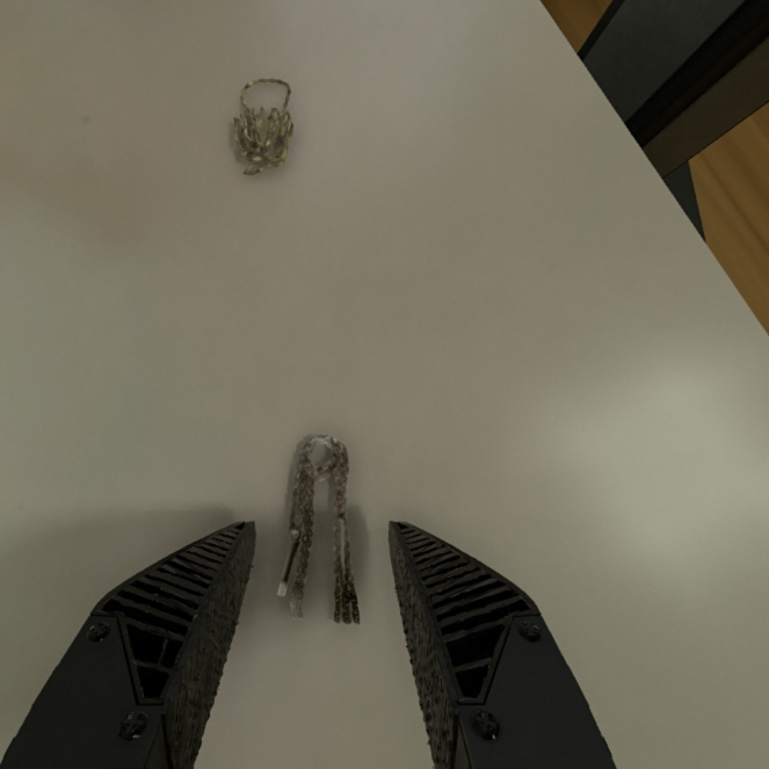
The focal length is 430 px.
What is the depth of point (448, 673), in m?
0.084
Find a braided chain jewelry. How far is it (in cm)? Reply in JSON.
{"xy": [311, 476], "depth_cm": 15.8}
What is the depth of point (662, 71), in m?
0.361
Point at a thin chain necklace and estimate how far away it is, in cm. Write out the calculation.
Pixel: (265, 130)
Endpoints: (234, 126), (293, 126)
Span in the image = 293 - 234 = 59 px
True span ≈ 2.4 cm
Depth = focal length × true span / span in the image = 430 × 2.4 / 59 = 17.5 cm
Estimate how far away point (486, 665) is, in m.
0.086
